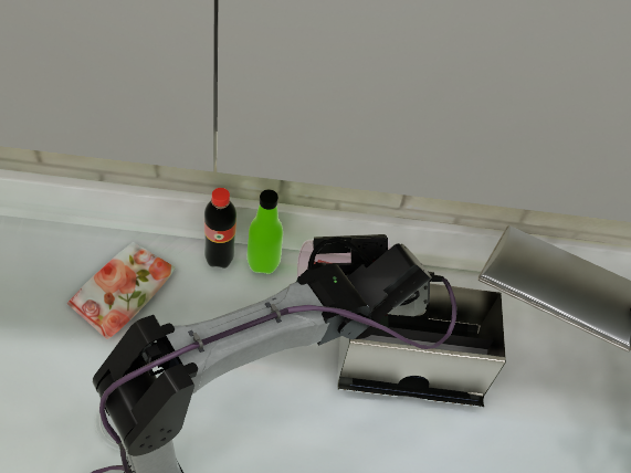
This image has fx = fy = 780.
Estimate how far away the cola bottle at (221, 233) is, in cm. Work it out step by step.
Real span ~ 5.2 cm
Edge pixels: (204, 233), (235, 233)
Span in pixels = 235 - 204 = 31 px
Depth = focal length * real span / span in pixels = 780 * 5.2 / 31 = 130.8 cm
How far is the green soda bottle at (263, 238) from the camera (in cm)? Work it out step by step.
Real span ~ 5.8 cm
Edge pixels: (248, 238), (282, 240)
Span in pixels = sqrt((282 - 248)**2 + (240 - 238)**2) = 34 px
Depth = focal length * real span / span in pixels = 780 * 5.8 / 34 = 133.1 cm
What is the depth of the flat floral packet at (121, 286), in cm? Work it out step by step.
Real span ~ 17.1 cm
Edge pixels: (88, 321), (154, 254)
Span in pixels = sqrt((154 - 88)**2 + (321 - 254)**2) = 94 px
Depth = focal length * real span / span in pixels = 780 * 17.1 / 94 = 141.9 cm
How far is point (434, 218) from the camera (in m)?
1.385
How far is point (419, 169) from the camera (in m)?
0.711
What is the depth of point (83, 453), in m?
1.203
